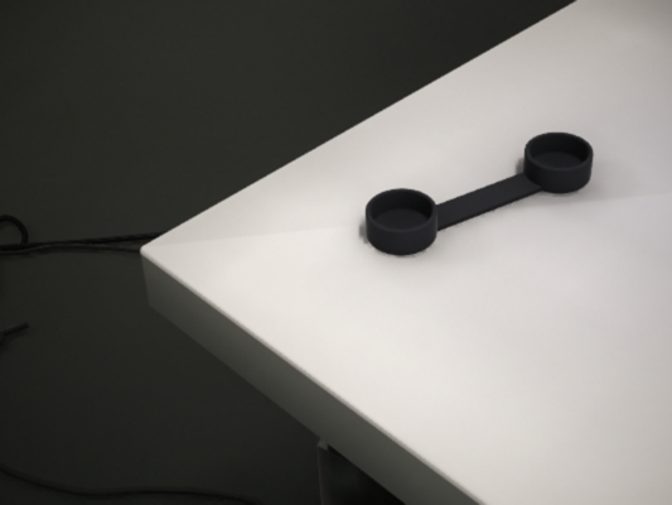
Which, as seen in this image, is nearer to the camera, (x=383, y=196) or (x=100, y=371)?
(x=383, y=196)

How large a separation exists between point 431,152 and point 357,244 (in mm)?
58

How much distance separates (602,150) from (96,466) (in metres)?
1.00

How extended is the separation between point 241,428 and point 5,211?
593 mm

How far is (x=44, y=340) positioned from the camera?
145.7 centimetres

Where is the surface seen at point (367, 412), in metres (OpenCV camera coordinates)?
(0.009, 0.044, 0.308)

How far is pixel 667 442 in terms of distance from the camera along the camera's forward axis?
294 mm

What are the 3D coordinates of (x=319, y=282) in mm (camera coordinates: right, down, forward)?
(-5, 9, 351)

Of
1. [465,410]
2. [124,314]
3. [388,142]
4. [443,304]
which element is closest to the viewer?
[465,410]

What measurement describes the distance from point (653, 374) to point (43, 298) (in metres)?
1.30

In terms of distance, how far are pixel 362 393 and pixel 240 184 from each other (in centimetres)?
140.9

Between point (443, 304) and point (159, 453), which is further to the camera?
point (159, 453)

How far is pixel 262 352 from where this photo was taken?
336 millimetres

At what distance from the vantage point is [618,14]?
0.48m

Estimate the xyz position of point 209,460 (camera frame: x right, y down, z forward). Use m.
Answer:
(-0.145, 0.238, 1.285)

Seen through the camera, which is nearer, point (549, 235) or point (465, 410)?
point (465, 410)

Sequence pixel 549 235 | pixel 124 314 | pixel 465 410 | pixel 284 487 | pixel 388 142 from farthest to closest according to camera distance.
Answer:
pixel 124 314 → pixel 284 487 → pixel 388 142 → pixel 549 235 → pixel 465 410

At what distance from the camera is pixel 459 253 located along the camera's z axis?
14.12 inches

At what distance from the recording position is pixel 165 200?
1686 mm

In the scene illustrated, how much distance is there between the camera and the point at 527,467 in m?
0.29

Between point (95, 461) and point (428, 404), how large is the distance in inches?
41.26

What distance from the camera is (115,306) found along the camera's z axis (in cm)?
150.3

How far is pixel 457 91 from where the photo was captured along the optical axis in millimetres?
435
